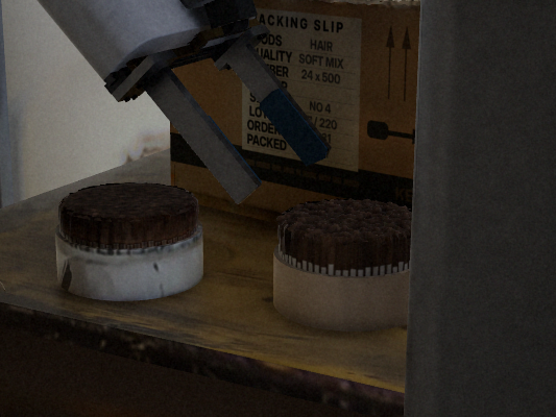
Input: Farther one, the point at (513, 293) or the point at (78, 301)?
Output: the point at (78, 301)
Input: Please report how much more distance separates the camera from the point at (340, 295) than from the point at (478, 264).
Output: roughly 17.5 inches
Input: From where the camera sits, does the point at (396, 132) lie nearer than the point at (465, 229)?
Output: no
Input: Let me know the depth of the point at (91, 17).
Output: roughly 27.3 inches
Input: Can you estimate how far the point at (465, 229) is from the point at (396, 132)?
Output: roughly 21.8 inches
